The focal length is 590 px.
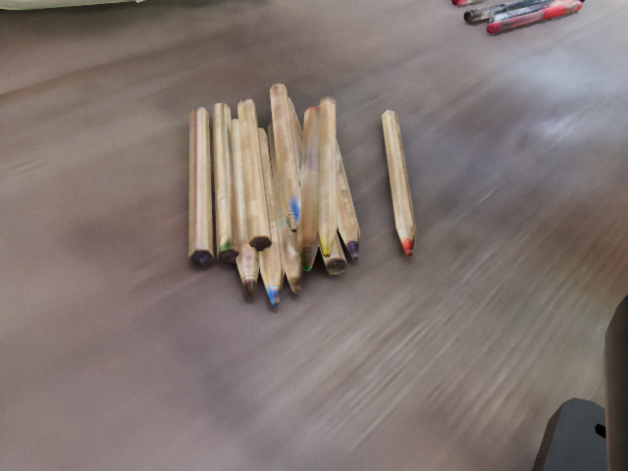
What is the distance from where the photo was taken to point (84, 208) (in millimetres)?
272

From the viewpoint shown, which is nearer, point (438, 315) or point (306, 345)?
point (306, 345)

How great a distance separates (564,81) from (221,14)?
271 millimetres

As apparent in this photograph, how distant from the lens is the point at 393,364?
0.783 feet

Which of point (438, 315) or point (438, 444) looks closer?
point (438, 444)

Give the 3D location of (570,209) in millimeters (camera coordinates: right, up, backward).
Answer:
(148, 15, -338)

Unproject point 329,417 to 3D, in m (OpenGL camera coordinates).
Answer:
(0.006, -0.067, -0.217)

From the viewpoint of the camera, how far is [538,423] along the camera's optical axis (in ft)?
0.756

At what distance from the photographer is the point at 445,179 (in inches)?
13.34

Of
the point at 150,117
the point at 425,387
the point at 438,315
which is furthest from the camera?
the point at 150,117

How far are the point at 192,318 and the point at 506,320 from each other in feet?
0.458

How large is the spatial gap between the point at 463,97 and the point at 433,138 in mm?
66

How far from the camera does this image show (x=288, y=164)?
0.968 ft

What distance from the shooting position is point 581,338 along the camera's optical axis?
0.877ft

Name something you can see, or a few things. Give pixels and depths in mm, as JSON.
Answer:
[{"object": "wooden pencil", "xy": [225, 199], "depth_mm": 279}, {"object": "colouring pencil", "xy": [404, 197], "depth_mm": 305}]

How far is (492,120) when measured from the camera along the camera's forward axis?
39.8 cm

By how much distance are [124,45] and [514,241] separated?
274mm

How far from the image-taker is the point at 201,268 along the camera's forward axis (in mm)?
258
